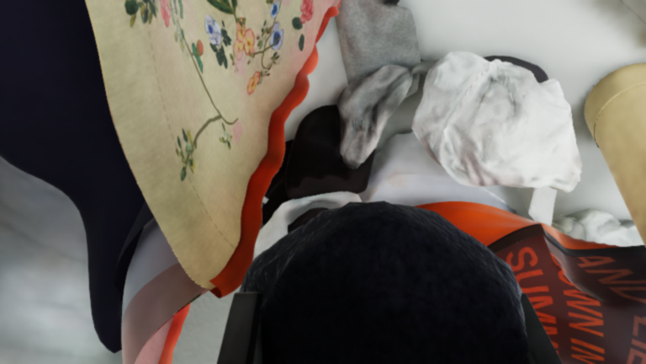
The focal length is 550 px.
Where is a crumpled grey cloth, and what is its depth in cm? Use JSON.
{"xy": [375, 94], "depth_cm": 54.3}
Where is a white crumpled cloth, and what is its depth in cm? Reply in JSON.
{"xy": [469, 93], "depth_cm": 45.8}
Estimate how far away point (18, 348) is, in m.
0.40
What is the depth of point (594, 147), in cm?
61.1
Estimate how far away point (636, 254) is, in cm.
51.8
